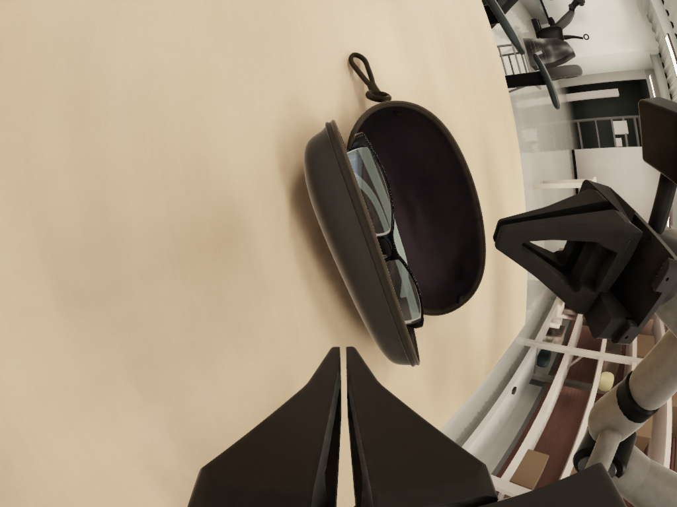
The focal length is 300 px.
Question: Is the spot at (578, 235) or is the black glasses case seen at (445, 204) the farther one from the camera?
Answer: black glasses case seen at (445, 204)

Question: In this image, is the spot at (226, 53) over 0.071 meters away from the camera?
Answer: Yep

